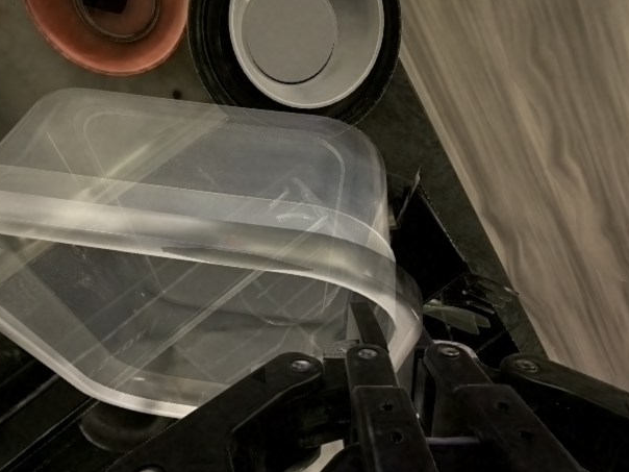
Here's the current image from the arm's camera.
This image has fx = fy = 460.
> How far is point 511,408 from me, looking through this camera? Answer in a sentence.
The depth is 0.09 m.
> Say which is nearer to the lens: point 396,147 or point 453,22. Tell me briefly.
Going with point 396,147.
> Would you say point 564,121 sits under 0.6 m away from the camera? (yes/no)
no
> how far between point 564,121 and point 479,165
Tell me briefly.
Best guess: 0.30 m.
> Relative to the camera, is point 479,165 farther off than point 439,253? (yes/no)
yes
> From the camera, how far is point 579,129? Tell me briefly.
Looks like 1.52 m.
